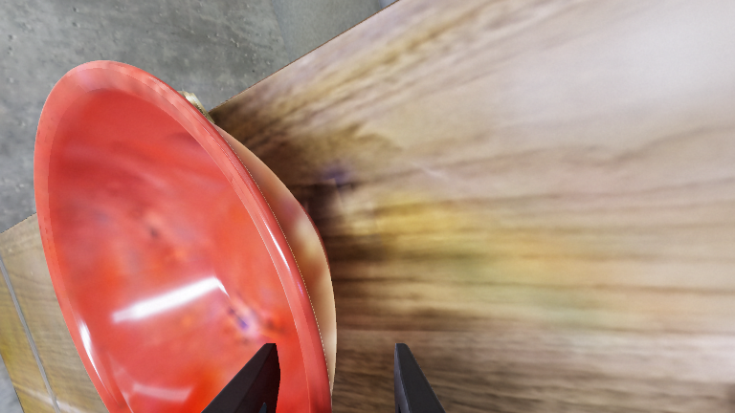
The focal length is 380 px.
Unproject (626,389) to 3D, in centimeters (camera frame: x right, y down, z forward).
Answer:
(7.2, 5.1, 10.4)

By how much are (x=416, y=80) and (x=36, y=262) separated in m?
0.448

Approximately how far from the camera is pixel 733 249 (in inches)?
3.35

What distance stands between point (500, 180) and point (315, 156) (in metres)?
0.070

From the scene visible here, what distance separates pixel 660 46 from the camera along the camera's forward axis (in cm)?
8.4

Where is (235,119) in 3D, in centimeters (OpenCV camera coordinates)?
(-5.8, -3.8, 16.7)

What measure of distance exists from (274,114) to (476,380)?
0.126m

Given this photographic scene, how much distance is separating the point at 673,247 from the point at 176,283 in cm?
19.8

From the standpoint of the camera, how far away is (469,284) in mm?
123

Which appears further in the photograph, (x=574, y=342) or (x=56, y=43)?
(x=56, y=43)

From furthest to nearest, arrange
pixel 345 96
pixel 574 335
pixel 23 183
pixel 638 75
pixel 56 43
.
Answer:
pixel 56 43
pixel 23 183
pixel 345 96
pixel 574 335
pixel 638 75

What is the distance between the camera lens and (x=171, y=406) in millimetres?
171

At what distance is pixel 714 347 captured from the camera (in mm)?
91

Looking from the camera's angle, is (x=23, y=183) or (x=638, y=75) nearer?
(x=638, y=75)

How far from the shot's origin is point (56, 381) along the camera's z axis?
1.468 ft

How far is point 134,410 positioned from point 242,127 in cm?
13.6

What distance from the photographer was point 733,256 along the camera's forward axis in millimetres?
85

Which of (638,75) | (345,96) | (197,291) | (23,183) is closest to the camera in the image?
(638,75)

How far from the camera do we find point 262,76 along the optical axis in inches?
45.14

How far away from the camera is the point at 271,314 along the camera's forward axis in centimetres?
17.7

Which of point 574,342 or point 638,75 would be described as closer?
point 638,75

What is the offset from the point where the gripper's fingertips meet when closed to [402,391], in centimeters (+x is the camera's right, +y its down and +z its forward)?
(1.7, -0.2, -2.4)

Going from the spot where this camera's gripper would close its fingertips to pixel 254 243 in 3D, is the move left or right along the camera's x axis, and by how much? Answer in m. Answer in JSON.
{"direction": "left", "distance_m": 0.043}

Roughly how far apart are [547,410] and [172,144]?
0.162 m

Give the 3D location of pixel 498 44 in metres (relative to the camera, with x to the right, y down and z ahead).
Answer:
(0.035, -0.044, 0.102)

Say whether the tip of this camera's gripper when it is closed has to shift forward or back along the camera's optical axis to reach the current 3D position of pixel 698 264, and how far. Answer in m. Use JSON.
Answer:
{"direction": "back", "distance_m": 0.020}

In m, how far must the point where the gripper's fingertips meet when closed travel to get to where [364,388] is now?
0.063
